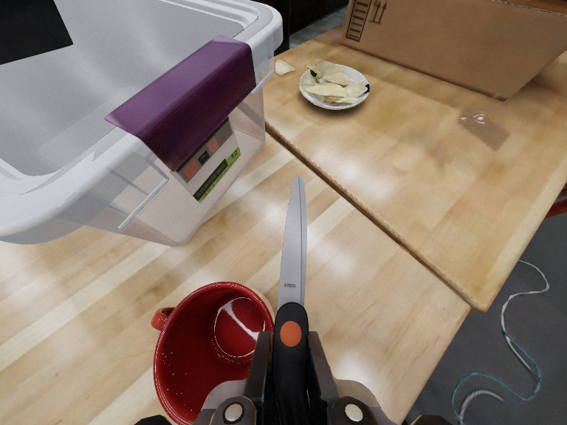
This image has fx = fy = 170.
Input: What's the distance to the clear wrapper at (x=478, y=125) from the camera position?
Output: Seen from the camera, the clear wrapper at (x=478, y=125) lies at a depth of 31.9 centimetres.
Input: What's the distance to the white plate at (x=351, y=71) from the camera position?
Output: Seen from the camera, the white plate at (x=351, y=71) lies at a depth of 35.9 centimetres.
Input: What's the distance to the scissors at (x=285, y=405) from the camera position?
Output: Seen from the camera, the scissors at (x=285, y=405) lies at a depth of 7.3 centimetres.
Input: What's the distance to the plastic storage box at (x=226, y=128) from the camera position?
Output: Seen from the camera, the plastic storage box at (x=226, y=128) lies at a depth of 19.4 centimetres.
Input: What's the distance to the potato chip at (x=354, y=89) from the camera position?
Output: Seen from the camera, the potato chip at (x=354, y=89) lies at a depth of 33.9 centimetres.
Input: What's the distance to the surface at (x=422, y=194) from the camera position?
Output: Seen from the camera, the surface at (x=422, y=194) lies at a depth of 26.7 centimetres.
